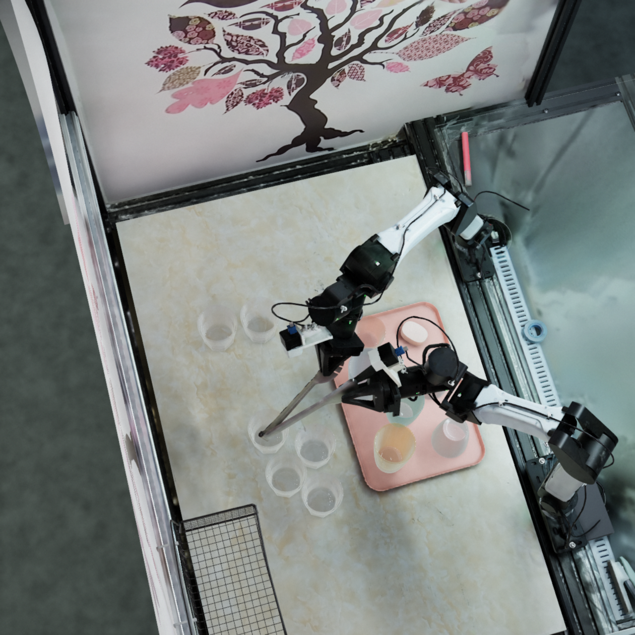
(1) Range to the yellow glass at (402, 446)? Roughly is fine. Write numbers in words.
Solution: Two hundred fifty-seven centimetres.
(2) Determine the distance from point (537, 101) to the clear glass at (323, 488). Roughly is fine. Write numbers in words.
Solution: One hundred four centimetres.
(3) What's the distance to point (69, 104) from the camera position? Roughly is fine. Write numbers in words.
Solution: Two hundred thirty-five centimetres.
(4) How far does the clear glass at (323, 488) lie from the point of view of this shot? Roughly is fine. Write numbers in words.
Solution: Two hundred fifty-seven centimetres.
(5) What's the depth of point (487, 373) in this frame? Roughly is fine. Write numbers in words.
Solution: Two hundred sixty-seven centimetres.
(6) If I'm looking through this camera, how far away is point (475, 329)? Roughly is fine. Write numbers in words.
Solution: Two hundred seventy centimetres.
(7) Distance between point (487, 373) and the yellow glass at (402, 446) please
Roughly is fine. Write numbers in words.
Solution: Twenty-six centimetres.
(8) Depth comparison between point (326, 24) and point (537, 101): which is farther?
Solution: Point (537, 101).
